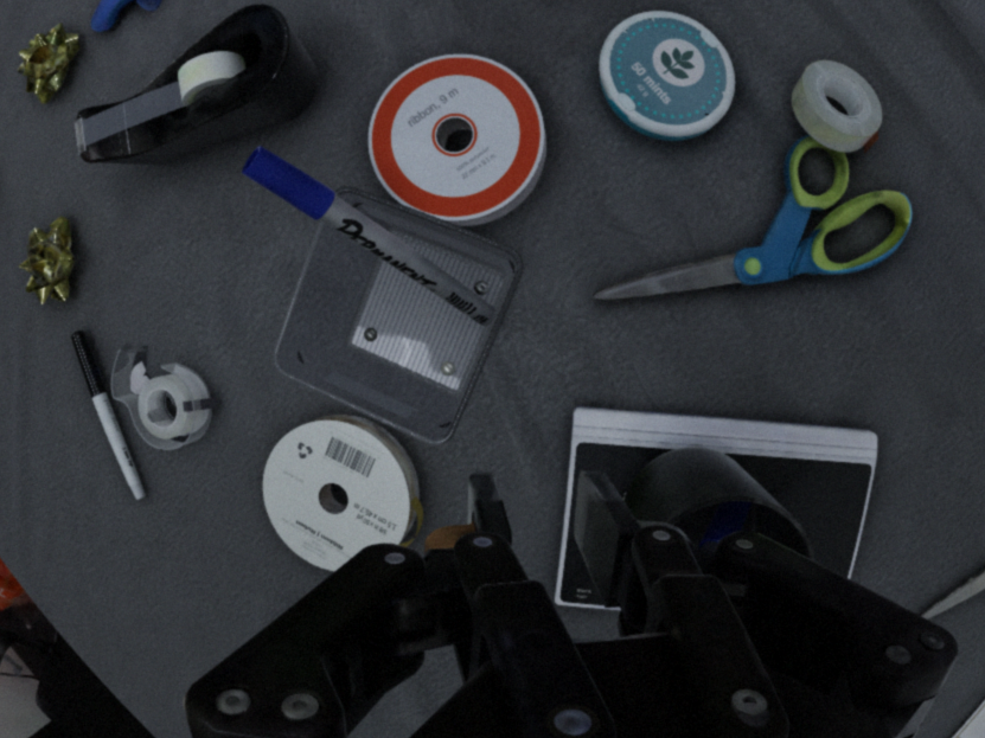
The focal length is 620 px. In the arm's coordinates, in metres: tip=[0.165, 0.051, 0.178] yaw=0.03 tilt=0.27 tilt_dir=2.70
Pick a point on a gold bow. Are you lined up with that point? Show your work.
Gold bow: at (53, 251)
Spot straight below the gripper: (554, 399)
Offset right in the image ≈ -0.355 m
Offset up in the image ≈ 0.107 m
Image right, in the arm's axes = (cos(yaw), sin(yaw)) = (cos(0.03), sin(0.03)) = (1.000, 0.030)
Image up, in the arm's axes = (-sin(yaw), cos(yaw)) = (-0.030, 1.000)
Move = offset right × image right + offset up × image up = -0.355 × (1.000, 0.030) + 0.107 × (-0.030, 1.000) = (-0.358, 0.096) m
New position = tip + move = (0.165, 0.051) + (-0.358, 0.096) = (-0.193, 0.147) m
Length of the move = √((-0.358)² + 0.096²) = 0.371 m
Lined up (within 0.02 m)? 0.371 ≥ 0.02, so no
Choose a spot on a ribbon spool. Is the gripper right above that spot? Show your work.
Ribbon spool: at (496, 187)
Spot straight below the gripper: (554, 399)
Offset right in the image ≈ -0.031 m
Offset up in the image ≈ 0.119 m
Image right, in the arm's axes = (cos(yaw), sin(yaw)) = (cos(0.03), sin(0.03)) = (1.000, 0.030)
Image up, in the arm's axes = (-sin(yaw), cos(yaw)) = (-0.030, 1.000)
Move = offset right × image right + offset up × image up = -0.031 × (1.000, 0.030) + 0.119 × (-0.030, 1.000) = (-0.035, 0.118) m
New position = tip + move = (0.165, 0.051) + (-0.035, 0.118) = (0.130, 0.169) m
Length of the move = √((-0.035)² + 0.118²) = 0.123 m
Lined up (within 0.02 m)? 0.123 ≥ 0.02, so no
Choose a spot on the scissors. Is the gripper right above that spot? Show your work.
Scissors: at (790, 217)
Spot straight below the gripper: (554, 399)
Offset right in the image ≈ 0.137 m
Offset up in the image ≈ 0.112 m
Image right, in the arm's axes = (cos(yaw), sin(yaw)) = (cos(0.03), sin(0.03)) = (1.000, 0.030)
Image up, in the arm's axes = (-sin(yaw), cos(yaw)) = (-0.030, 1.000)
Move = offset right × image right + offset up × image up = 0.137 × (1.000, 0.030) + 0.112 × (-0.030, 1.000) = (0.134, 0.116) m
New position = tip + move = (0.165, 0.051) + (0.134, 0.116) = (0.299, 0.167) m
Length of the move = √(0.134² + 0.116²) = 0.177 m
Lined up (within 0.02 m)? 0.177 ≥ 0.02, so no
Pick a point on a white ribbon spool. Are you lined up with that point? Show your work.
White ribbon spool: at (353, 459)
Spot straight below the gripper: (554, 399)
Offset right in the image ≈ -0.116 m
Offset up in the image ≈ -0.038 m
Image right, in the arm's axes = (cos(yaw), sin(yaw)) = (cos(0.03), sin(0.03)) = (1.000, 0.030)
Image up, in the arm's axes = (-sin(yaw), cos(yaw)) = (-0.030, 1.000)
Move = offset right × image right + offset up × image up = -0.116 × (1.000, 0.030) + (-0.038) × (-0.030, 1.000) = (-0.115, -0.041) m
New position = tip + move = (0.165, 0.051) + (-0.115, -0.041) = (0.050, 0.010) m
Length of the move = √((-0.115)² + (-0.041)²) = 0.122 m
Lined up (within 0.02 m)? 0.122 ≥ 0.02, so no
